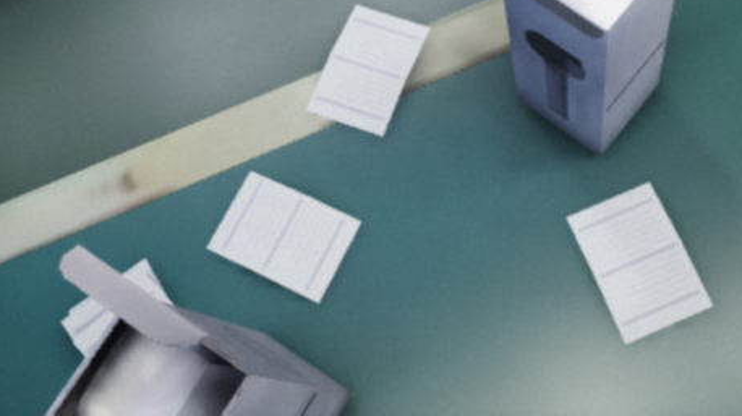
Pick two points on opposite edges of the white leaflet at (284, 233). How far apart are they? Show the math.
Physical size ≈ 5.7 cm
Edges: (264, 275), (304, 194)
Apparent size = √((304 - 264)² + (275 - 194)²) = 90 px
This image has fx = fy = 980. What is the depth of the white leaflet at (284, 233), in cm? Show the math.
Distance = focal length × physical size / apparent size = 980 × 5.7 / 90 = 62.1 cm
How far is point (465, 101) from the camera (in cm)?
65.3
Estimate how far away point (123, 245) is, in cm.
64.0
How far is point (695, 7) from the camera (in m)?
0.661
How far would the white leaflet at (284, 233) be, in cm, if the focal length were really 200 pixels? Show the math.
Distance = focal length × physical size / apparent size = 200 × 5.7 / 90 = 12.7 cm
